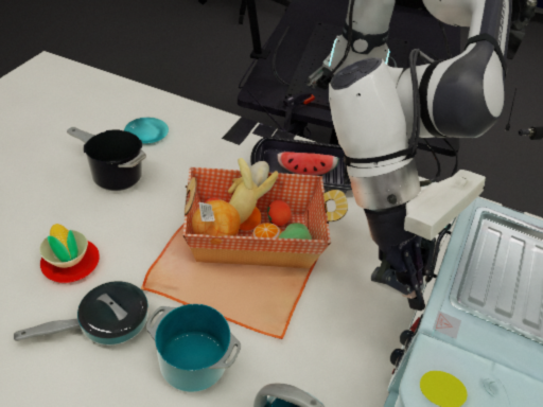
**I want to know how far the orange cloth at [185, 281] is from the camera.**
958 mm

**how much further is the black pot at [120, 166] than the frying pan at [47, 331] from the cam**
217 mm

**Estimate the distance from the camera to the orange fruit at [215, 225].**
905 mm

